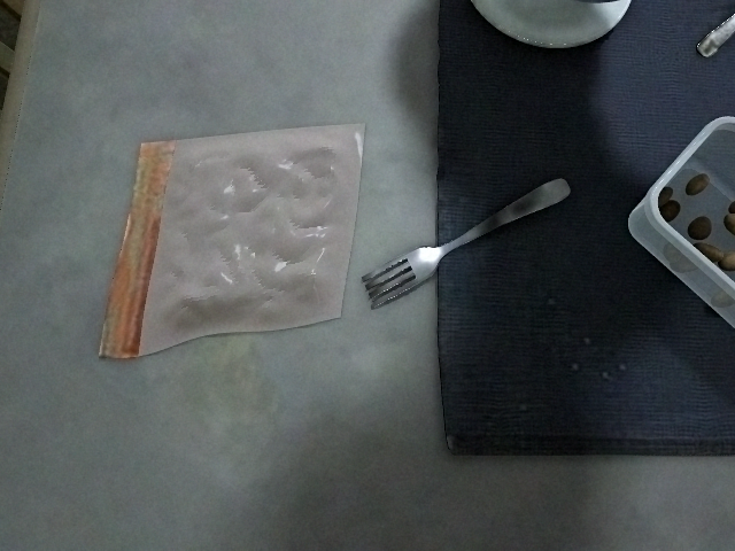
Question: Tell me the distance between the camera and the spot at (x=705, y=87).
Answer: about 41.5 cm

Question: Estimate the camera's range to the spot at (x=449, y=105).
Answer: about 39.8 cm

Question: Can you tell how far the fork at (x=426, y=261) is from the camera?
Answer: about 37.0 cm

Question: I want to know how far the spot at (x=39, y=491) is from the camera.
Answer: about 33.2 cm

